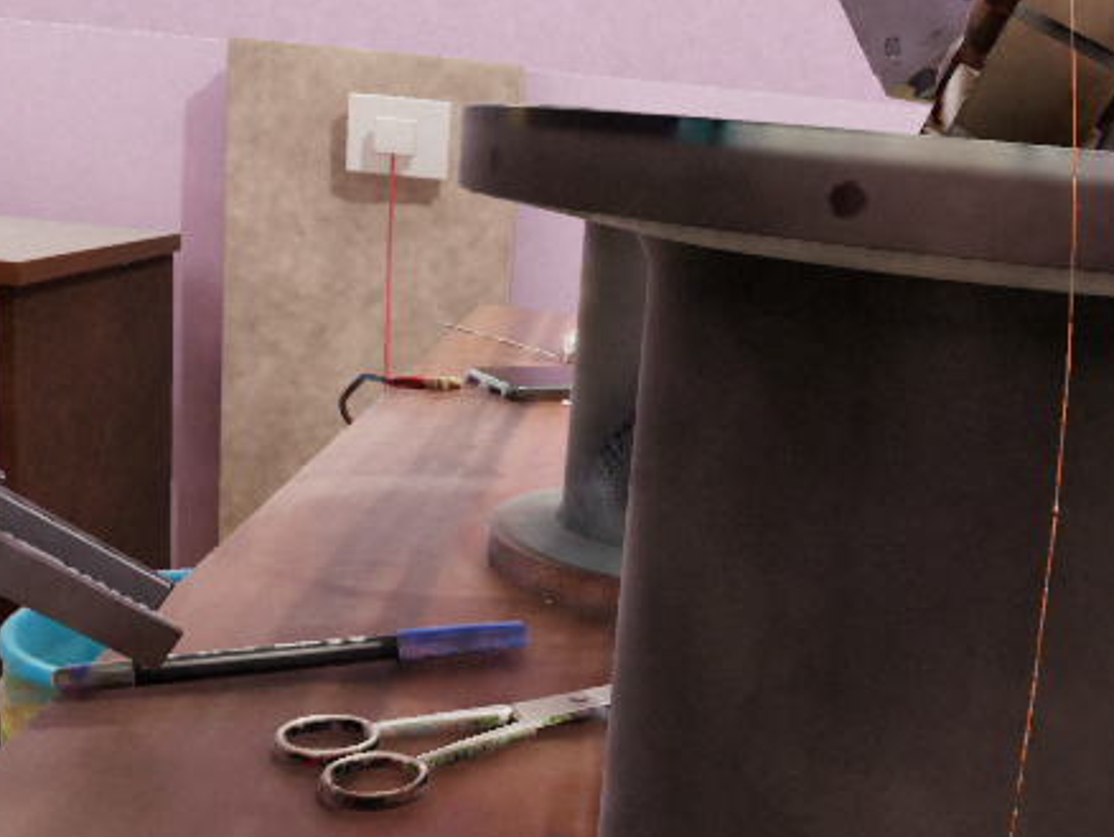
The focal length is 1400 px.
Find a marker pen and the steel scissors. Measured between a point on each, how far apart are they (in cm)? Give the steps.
Marker pen: at (334, 652), depth ≈ 41.8 cm
Steel scissors: at (520, 723), depth ≈ 38.5 cm
Difference in the image plane ≈ 6.1 cm
Depth difference = 41.8 - 38.5 = 3.3 cm
Distance = √(difference in the image plane² + depth difference²) = √(6.1² + 3.3²) = 6.9 cm
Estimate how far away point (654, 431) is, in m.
0.20
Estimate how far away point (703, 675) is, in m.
0.20
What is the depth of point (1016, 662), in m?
0.18
